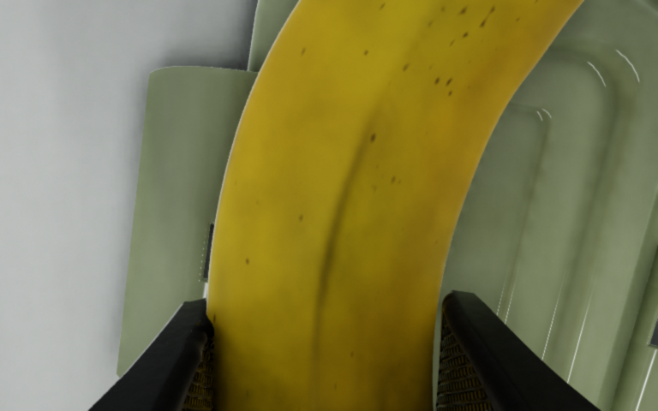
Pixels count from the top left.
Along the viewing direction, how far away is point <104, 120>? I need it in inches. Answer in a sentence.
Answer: The camera sees point <104, 120> at a depth of 6.4 in.
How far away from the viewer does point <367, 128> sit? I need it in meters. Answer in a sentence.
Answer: The z-distance from the camera to point <367, 128> is 0.086 m.
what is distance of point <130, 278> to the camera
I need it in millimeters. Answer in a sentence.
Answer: Measured from the camera, point <130, 278> is 154 mm away.
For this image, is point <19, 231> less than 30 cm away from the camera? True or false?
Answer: True.
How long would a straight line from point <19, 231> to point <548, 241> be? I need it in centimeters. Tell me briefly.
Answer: Straight-line distance, point <19, 231> to point <548, 241>: 12.7 cm.
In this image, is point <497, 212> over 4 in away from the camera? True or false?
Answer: True.
